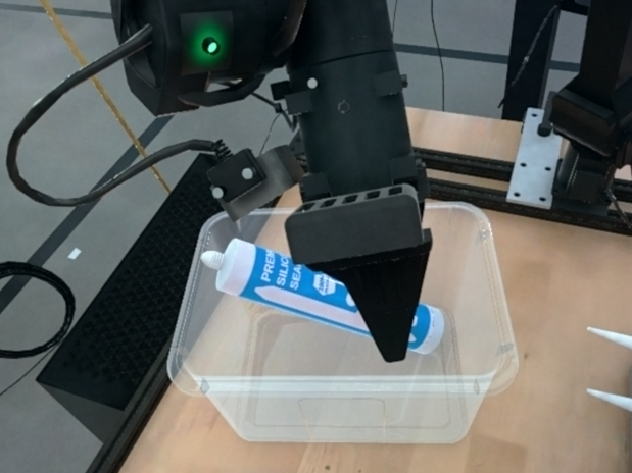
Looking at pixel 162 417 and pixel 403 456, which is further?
pixel 162 417

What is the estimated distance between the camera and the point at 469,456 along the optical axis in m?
0.487

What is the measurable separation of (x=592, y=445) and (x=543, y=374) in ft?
0.243

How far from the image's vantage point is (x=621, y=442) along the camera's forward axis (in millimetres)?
481

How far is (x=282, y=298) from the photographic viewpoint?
0.473 meters

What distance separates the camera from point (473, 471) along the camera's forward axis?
0.478m

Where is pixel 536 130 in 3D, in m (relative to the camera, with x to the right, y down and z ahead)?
(0.295, -0.142, 0.728)

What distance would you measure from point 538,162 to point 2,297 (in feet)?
5.653

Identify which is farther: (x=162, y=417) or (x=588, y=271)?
(x=588, y=271)

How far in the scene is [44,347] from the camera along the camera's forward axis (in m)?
1.319

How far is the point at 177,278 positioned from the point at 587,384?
72.5 cm

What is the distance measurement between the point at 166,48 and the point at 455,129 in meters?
0.641

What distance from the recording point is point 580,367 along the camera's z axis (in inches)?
20.89

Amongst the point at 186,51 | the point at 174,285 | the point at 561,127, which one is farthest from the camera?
the point at 174,285

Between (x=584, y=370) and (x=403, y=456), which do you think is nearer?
(x=403, y=456)

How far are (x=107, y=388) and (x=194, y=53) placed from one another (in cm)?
79.8

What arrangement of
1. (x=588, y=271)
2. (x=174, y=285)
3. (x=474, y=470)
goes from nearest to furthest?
(x=474, y=470) → (x=588, y=271) → (x=174, y=285)

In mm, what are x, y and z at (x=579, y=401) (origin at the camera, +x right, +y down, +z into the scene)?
(247, 155, 509)

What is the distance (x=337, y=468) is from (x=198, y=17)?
41.4 cm

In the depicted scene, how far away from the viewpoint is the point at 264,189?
0.924 feet

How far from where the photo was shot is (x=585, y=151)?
59.0cm

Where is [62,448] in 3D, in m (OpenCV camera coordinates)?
(-0.657, 0.550, 1.415)

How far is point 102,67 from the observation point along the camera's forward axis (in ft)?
0.712
